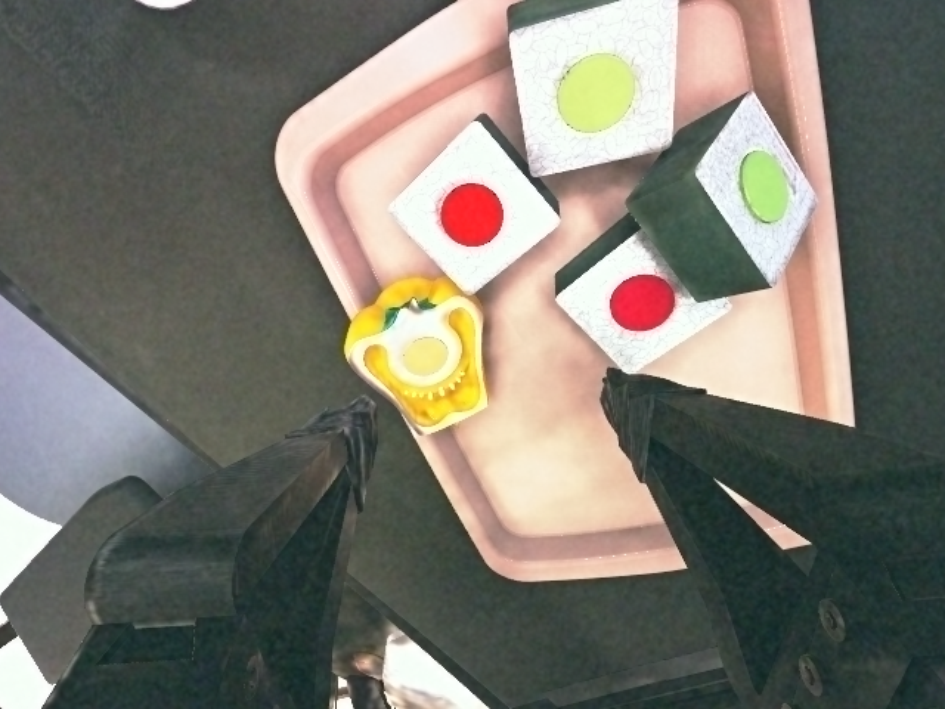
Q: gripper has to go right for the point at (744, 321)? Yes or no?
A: yes
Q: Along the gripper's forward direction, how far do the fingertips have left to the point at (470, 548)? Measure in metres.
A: approx. 0.055 metres
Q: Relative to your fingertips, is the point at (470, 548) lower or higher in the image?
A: lower
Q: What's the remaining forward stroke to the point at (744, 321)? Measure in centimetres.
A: approx. 3.5 centimetres
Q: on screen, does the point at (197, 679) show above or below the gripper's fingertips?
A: below
